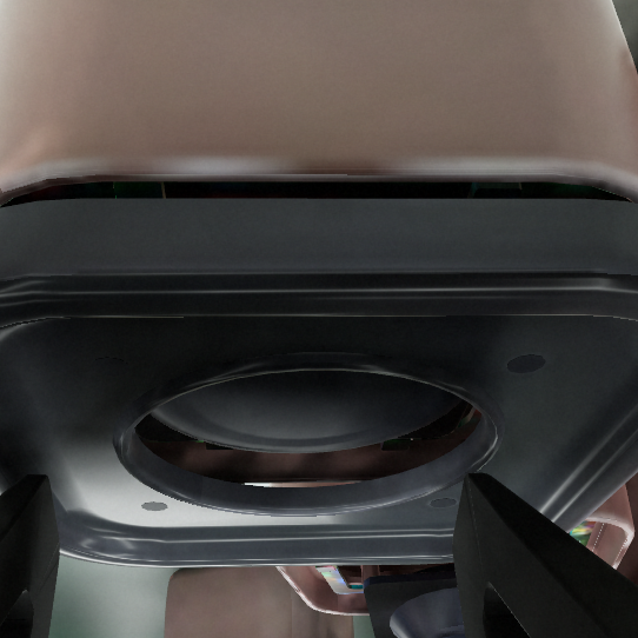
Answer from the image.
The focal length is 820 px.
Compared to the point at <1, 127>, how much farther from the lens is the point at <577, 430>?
The point at <577, 430> is farther by 0.9 inches.
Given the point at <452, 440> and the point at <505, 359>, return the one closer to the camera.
The point at <505, 359> is nearer the lens.
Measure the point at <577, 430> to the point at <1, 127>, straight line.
The distance is about 3.0 inches.
